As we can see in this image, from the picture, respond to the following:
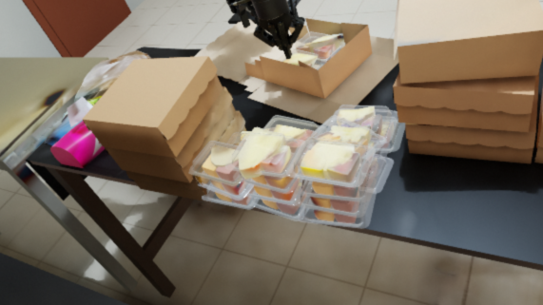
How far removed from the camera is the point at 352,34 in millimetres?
1167

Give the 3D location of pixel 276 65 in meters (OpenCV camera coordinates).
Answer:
(0.012, -0.233, 1.147)

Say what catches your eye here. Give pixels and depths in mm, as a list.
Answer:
- clear plastic food container [339,168]: 689 mm
- flat cardboard sheet [291,98]: 1133 mm
- cardboard box [495,100]: 697 mm

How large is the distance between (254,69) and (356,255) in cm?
88.9

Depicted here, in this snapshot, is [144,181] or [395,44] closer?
[395,44]

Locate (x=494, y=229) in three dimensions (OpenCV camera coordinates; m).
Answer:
(0.366, 0.127, 0.712)

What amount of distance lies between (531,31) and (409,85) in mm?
193

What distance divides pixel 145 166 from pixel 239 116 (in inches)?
9.50

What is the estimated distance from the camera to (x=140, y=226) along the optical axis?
2.21 m

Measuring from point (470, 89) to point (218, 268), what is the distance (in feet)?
4.68

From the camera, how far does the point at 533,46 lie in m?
0.65

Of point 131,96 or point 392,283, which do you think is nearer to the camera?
point 131,96

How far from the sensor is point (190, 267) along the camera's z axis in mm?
1923

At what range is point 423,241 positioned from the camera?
75.1 cm

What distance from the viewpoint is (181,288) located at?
185.9 cm

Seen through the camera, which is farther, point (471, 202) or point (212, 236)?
point (212, 236)

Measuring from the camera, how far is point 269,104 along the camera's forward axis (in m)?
1.14

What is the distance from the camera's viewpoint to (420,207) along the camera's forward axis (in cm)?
78.3
